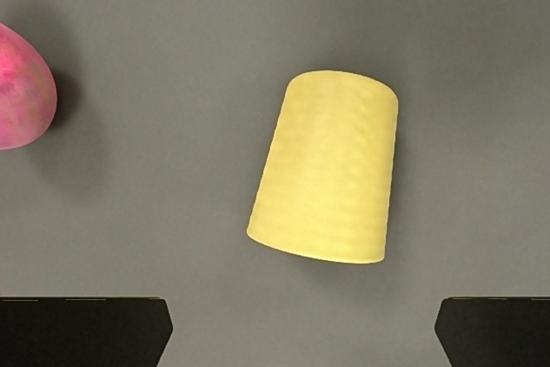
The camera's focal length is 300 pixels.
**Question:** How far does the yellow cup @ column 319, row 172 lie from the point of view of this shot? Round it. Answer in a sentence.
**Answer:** Measured from the camera, the yellow cup @ column 319, row 172 is 13 cm away.

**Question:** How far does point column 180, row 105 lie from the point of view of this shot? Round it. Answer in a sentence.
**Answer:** Measured from the camera, point column 180, row 105 is 21 cm away.

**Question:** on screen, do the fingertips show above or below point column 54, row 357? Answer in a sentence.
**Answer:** The fingertips appear above point column 54, row 357 in the camera image.

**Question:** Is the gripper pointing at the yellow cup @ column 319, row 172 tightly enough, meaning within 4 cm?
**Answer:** Yes

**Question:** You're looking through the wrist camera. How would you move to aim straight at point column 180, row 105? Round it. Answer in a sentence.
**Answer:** To face point column 180, row 105 head-on, the hand should translate 8 cm left and 3 cm up.

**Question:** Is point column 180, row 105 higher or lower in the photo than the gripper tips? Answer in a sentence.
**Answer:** In the photo, point column 180, row 105 appears higher than the gripper tips.

